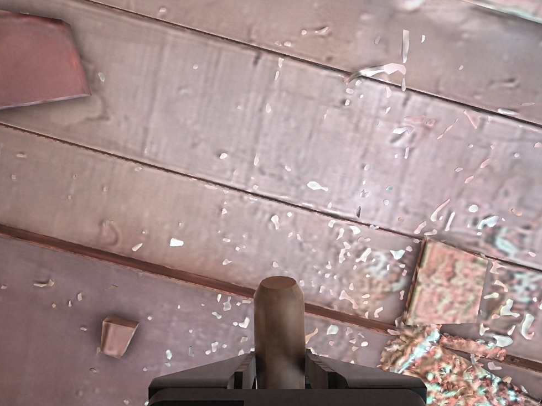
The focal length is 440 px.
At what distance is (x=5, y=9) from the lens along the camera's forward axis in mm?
272

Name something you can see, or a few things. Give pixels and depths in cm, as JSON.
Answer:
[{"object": "splinter", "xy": [359, 71], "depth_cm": 27.1}, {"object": "small reddish wood block", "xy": [114, 326], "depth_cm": 28.2}, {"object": "wood offcut", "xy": [458, 284], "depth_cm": 28.5}]

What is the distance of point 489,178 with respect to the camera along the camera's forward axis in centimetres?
28.2

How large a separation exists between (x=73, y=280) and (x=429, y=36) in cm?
27.3

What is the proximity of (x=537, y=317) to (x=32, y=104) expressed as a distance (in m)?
0.355

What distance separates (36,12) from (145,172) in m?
0.117

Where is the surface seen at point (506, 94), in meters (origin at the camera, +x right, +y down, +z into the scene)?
(0.145, -0.067, 0.274)

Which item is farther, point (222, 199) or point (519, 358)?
point (519, 358)

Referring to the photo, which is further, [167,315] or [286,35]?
[167,315]

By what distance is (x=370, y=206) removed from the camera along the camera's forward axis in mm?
285

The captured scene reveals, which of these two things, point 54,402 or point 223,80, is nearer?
point 223,80

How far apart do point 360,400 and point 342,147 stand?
0.193 m

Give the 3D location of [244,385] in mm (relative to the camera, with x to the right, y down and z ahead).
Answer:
(-8, 54, 132)

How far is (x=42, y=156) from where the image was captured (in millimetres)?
285

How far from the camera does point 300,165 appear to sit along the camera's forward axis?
282 millimetres

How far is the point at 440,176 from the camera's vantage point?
0.925ft

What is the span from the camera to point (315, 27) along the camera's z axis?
0.886 feet

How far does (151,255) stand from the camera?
0.293 metres
